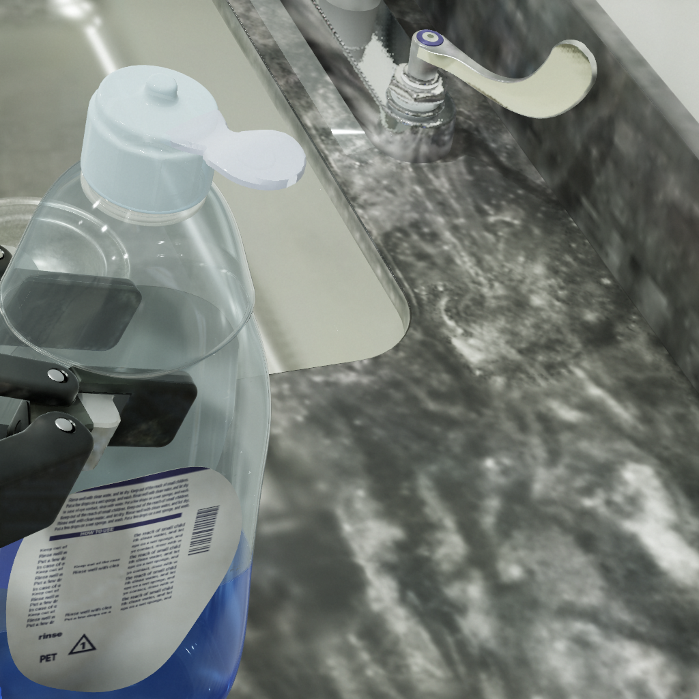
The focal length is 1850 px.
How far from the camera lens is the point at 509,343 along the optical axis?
0.920 m

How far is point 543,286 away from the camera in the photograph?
0.958m

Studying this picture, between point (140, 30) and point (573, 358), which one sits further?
point (140, 30)

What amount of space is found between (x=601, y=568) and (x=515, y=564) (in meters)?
0.039

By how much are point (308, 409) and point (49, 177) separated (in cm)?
39.5

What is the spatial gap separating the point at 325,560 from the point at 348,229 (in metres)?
0.252

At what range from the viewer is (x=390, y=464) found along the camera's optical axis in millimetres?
843

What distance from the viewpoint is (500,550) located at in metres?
0.816

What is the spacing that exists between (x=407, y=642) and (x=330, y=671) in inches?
1.47

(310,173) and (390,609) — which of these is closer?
(390,609)

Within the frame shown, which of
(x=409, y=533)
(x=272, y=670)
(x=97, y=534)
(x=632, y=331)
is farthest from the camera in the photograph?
(x=632, y=331)

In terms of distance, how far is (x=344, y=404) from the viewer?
2.843ft

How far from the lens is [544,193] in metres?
1.018

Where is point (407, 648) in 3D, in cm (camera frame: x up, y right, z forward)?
(-12.4, 2.4, 76.6)

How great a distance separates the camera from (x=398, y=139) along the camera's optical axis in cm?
100.9

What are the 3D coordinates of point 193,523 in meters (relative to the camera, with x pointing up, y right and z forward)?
(-0.048, -0.043, 0.516)

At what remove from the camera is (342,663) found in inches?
29.71
